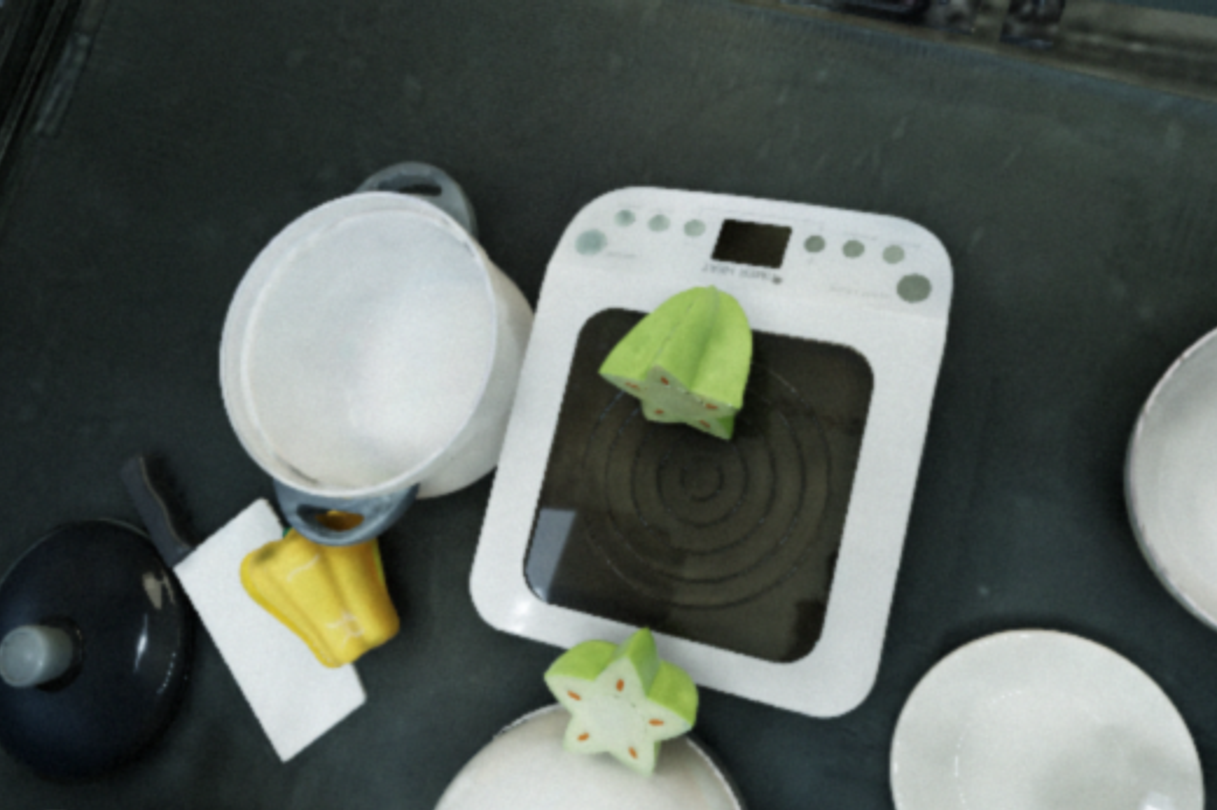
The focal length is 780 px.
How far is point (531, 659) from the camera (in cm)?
31.9
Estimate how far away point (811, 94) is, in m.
0.33
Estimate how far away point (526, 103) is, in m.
0.35
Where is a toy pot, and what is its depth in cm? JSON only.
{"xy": [360, 376], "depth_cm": 34.9}
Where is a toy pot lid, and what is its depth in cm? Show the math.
Pixel: (120, 647)
Endpoints: (87, 518), (87, 783)
Span in the image = 783 - 518 = 265 px
Physical span ≈ 12.0 cm
Depth = focal length × physical span / span in the image = 780 × 12.0 / 265 = 35.3 cm
